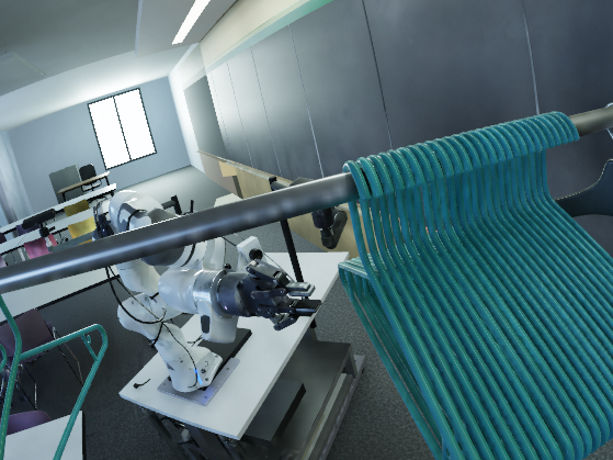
the metal clothes rail at (102, 247) camera range (cm): 30
pixel (166, 288) compared to pixel (523, 148), nearer: pixel (523, 148)
pixel (563, 260) distance from viewpoint (cm): 32
pixel (551, 217) camera depth (cm): 36
